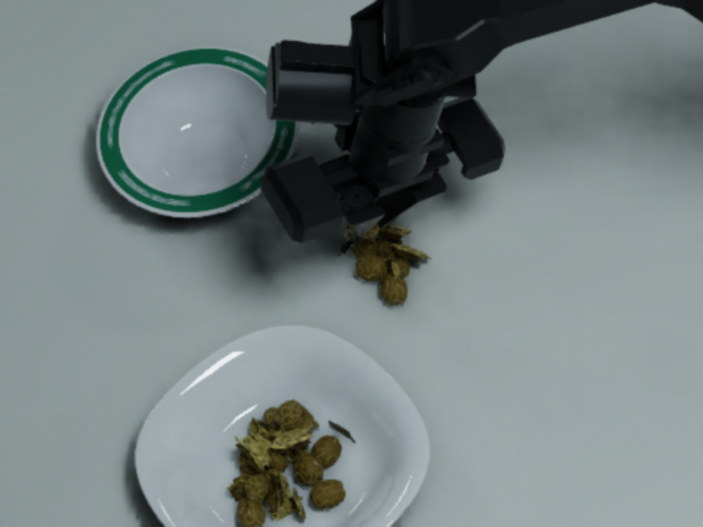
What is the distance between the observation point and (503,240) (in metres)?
2.523

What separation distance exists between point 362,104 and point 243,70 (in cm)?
33.5

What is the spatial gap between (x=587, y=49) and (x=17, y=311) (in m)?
0.518

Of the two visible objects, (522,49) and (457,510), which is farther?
(522,49)

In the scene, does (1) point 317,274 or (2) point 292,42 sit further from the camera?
(1) point 317,274

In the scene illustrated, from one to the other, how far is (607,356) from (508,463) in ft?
0.393

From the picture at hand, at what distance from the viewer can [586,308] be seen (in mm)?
2480

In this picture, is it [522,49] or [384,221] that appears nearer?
[384,221]

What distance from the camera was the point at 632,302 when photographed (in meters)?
2.478

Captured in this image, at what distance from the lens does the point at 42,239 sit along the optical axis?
257.9cm

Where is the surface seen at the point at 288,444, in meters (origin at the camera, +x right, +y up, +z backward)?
(-0.049, -0.139, -2.411)

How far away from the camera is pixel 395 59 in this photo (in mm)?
2243

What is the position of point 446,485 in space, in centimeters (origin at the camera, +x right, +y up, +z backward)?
(7.3, -17.0, -241.2)

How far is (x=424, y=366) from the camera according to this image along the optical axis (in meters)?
2.470

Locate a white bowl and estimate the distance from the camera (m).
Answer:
(206,140), 2.607 m

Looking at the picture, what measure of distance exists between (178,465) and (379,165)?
28.7 cm

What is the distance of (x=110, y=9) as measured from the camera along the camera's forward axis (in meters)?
2.697

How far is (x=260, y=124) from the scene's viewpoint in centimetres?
258.8
